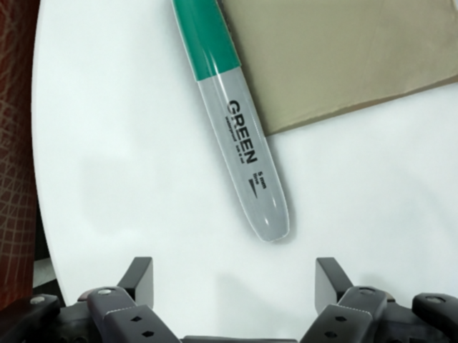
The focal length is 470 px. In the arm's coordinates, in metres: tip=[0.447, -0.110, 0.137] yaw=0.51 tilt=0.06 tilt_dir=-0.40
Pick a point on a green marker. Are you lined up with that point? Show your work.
Green marker: at (232, 124)
Going straight down, the gripper lands at: (230, 239)
Offset right in the image ≈ 0.001 m
Offset up in the image ≈ 0.060 m
Image right, in the arm's axes = (cos(yaw), sin(yaw)) = (cos(0.51), sin(0.51)) = (0.873, 0.488)
Image up, in the arm's axes = (-sin(yaw), cos(yaw)) = (-0.488, 0.873)
Move = offset right × image right + offset up × image up = 0.001 × (0.873, 0.488) + 0.060 × (-0.488, 0.873) = (-0.028, 0.053) m
Target = tip + move = (0.447, -0.110) + (-0.028, 0.053) = (0.419, -0.057) m
Length of the move = √((-0.028)² + 0.053²) = 0.060 m
Lined up (within 0.02 m)? 0.060 ≥ 0.02, so no
